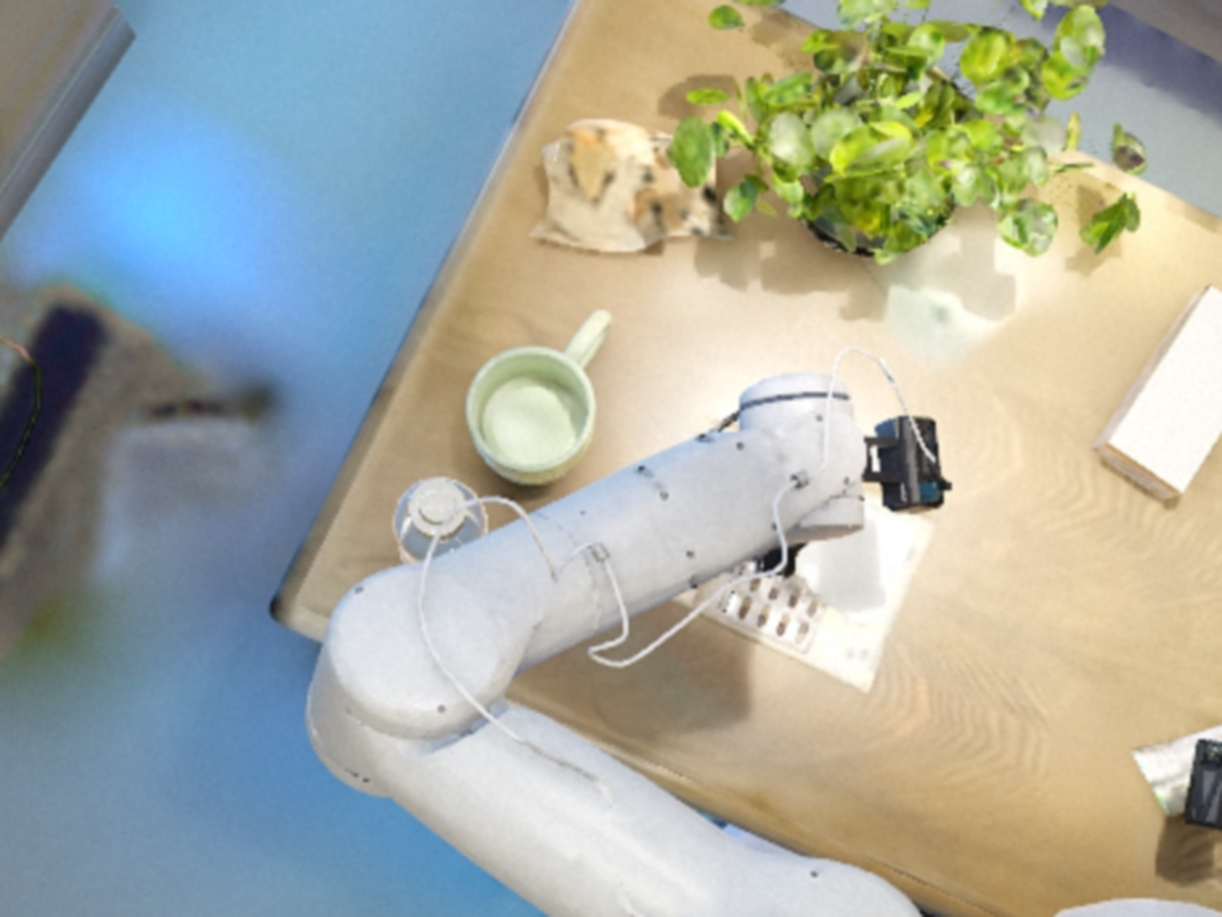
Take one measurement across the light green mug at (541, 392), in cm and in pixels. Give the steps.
Physical size ~ 9.9 cm
Edges: (472, 381), (595, 402)
Apparent size = sqrt((595 - 472)**2 + (402 - 381)**2) = 125 px
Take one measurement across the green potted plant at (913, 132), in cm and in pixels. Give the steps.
Physical size ~ 31.1 cm
Edges: (673, 132), (1080, 132)
Apparent size = 1080 - 673 = 407 px
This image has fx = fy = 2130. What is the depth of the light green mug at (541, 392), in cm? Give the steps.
Distance from the camera = focal length * physical size / apparent size = 2130 * 9.9 / 125 = 168.7 cm
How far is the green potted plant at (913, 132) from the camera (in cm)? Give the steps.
Distance from the camera = focal length * physical size / apparent size = 2130 * 31.1 / 407 = 162.8 cm
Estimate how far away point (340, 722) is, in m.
1.160
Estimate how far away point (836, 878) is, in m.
1.152
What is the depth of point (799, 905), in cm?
113.7
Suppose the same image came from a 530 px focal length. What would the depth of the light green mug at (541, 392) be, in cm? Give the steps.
Distance from the camera = focal length * physical size / apparent size = 530 * 9.9 / 125 = 42.0 cm
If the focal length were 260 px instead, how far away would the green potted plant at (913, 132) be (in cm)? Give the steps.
Distance from the camera = focal length * physical size / apparent size = 260 * 31.1 / 407 = 19.9 cm
